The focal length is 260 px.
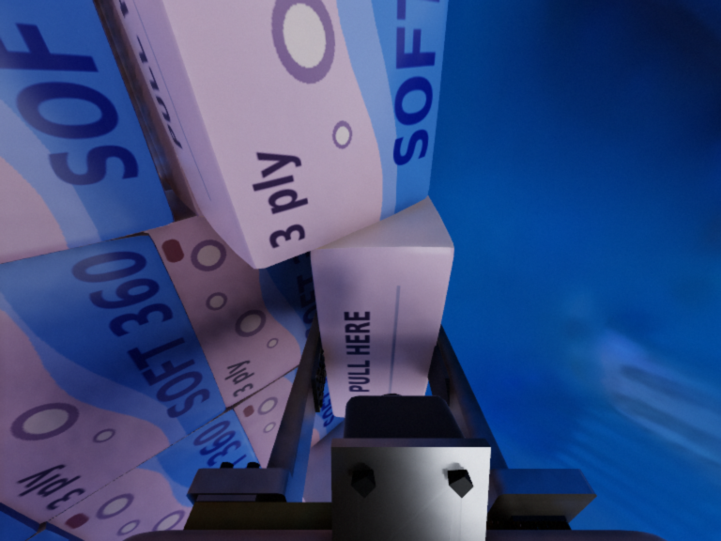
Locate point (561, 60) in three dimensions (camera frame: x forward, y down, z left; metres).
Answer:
(0.101, -0.080, -0.077)

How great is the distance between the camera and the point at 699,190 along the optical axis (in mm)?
90

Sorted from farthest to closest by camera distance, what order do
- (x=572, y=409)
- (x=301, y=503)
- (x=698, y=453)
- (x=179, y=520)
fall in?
1. (x=179, y=520)
2. (x=572, y=409)
3. (x=698, y=453)
4. (x=301, y=503)

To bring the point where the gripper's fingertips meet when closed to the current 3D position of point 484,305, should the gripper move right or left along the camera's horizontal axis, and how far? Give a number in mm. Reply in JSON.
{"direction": "right", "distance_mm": 70}

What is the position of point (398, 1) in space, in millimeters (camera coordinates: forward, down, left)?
(78, -79, -11)

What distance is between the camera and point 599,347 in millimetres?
131

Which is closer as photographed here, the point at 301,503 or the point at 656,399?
the point at 301,503

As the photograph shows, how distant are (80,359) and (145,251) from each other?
50 mm

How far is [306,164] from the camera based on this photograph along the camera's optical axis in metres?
0.081

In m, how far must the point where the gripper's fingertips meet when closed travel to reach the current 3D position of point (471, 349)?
0.081

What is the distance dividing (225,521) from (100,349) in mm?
89

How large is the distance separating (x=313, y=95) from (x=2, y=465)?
181 millimetres

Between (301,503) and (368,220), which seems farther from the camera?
(368,220)

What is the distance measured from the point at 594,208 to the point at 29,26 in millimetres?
192

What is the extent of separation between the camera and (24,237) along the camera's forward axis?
8.3 cm

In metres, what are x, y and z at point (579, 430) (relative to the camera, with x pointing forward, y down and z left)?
(0.156, 0.094, -0.129)

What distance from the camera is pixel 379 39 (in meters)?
0.079

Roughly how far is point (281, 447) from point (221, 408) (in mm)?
101

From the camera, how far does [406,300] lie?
0.363 feet

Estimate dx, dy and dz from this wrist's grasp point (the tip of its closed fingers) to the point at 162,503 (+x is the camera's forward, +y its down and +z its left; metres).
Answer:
(0.003, 0.113, 0.131)

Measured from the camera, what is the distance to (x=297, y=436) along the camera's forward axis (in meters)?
0.091

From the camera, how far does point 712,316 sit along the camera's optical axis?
100 mm

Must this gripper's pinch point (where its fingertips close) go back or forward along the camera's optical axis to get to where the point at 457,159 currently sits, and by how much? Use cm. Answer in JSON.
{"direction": "back", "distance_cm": 1.8}

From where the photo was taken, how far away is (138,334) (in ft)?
0.382

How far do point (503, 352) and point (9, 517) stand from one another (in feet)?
0.828

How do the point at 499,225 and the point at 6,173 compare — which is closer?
the point at 6,173

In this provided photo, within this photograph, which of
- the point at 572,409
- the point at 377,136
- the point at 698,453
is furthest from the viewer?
the point at 572,409
